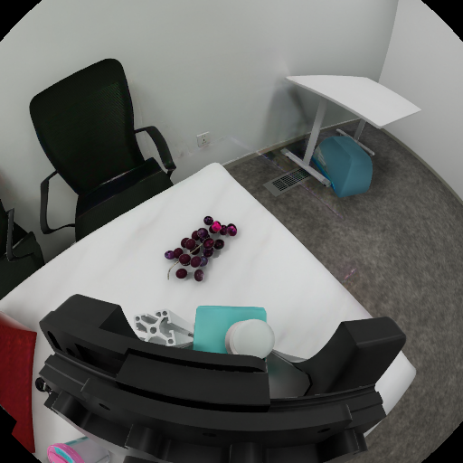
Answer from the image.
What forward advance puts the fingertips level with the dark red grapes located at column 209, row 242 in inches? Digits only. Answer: 7.9
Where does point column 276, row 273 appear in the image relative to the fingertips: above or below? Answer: above
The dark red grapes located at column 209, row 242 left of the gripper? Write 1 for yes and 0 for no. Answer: 1
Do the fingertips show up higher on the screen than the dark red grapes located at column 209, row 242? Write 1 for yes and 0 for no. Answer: 0
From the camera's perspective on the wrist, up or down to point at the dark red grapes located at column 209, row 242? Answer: up
